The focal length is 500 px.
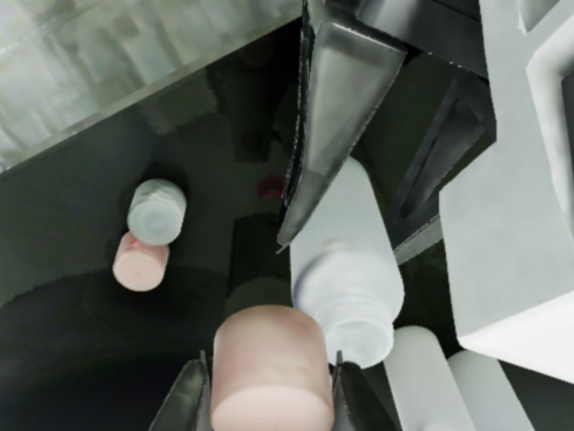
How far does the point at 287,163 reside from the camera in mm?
226

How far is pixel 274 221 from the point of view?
241 millimetres

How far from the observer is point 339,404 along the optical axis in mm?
88

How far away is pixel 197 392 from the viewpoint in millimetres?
86

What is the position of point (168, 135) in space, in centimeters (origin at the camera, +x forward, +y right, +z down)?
(21.5, -5.2, -3.4)

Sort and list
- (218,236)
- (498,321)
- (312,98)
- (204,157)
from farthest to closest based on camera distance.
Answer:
(218,236)
(204,157)
(312,98)
(498,321)

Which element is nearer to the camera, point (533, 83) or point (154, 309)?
point (533, 83)

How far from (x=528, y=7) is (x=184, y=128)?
16.3 centimetres

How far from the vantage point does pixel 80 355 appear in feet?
0.923

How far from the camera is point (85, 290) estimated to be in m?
0.256

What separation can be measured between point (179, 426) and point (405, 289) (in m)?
0.209

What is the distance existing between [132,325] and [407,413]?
0.153m

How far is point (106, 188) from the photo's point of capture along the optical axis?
0.741 feet

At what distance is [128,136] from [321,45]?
0.424ft

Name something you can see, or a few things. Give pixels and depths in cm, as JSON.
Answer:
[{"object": "grey cap", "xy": [149, 219], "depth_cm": 21.2}, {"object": "pink cap", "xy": [262, 395], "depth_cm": 8.6}]

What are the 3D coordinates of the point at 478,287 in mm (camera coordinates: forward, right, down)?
(63, 23, 9)

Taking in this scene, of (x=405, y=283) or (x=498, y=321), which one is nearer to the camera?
(x=498, y=321)

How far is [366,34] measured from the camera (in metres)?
0.109
